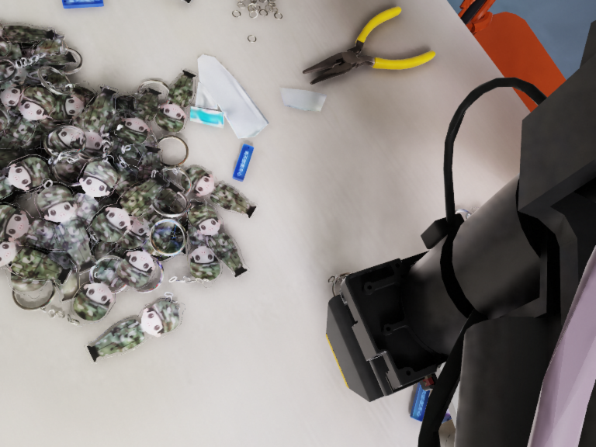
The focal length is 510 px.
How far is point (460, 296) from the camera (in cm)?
21.6
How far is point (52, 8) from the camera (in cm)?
38.7
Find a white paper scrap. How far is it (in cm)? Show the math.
Pixel: (292, 100)
Opposite edges: (281, 97), (323, 102)
Size in the image = sqrt((323 - 281)^2 + (102 - 97)^2) = 42 px
True size: about 3.5 cm
Depth = focal length * true size / size in the image = 510 * 3.5 / 42 = 42.5 cm
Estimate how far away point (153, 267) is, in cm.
32.5
